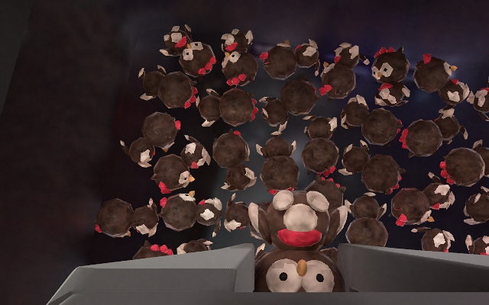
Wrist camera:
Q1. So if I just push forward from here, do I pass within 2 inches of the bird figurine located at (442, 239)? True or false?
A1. false

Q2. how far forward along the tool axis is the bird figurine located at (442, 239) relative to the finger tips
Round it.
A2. 5 inches

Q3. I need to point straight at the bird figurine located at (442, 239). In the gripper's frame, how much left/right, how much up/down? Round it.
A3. 4 inches right, then 2 inches down

